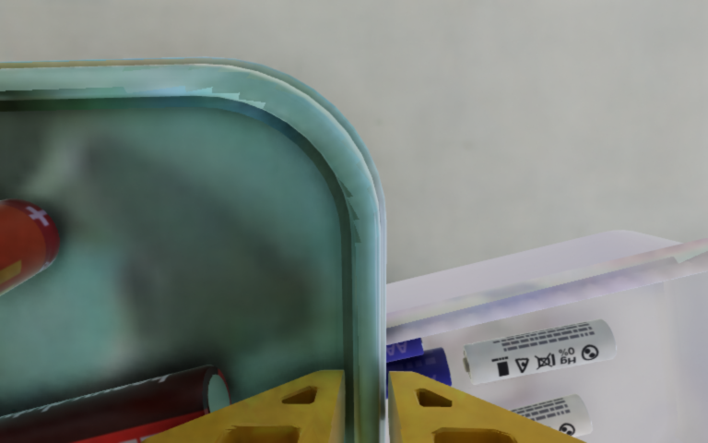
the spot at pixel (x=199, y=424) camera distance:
3 inches
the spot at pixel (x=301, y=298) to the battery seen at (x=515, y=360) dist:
4 inches
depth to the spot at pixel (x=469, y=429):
3 inches
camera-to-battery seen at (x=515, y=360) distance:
6 inches
